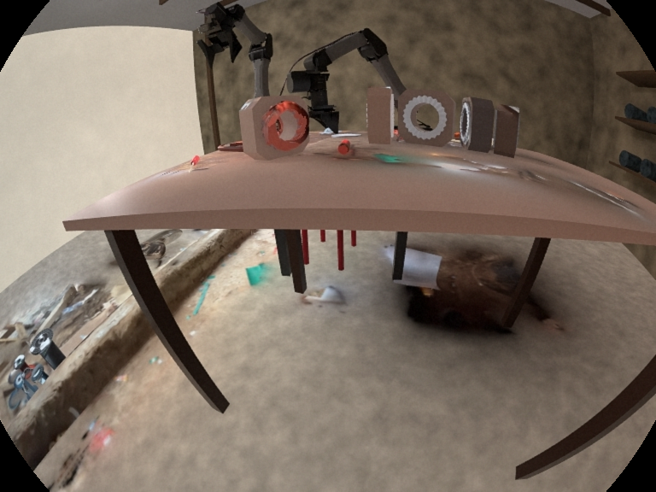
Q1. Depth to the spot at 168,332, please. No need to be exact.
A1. 51 centimeters

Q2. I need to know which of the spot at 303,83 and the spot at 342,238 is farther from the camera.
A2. The spot at 342,238

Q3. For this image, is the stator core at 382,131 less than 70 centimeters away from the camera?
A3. Yes

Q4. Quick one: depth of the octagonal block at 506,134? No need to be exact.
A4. 46 centimeters

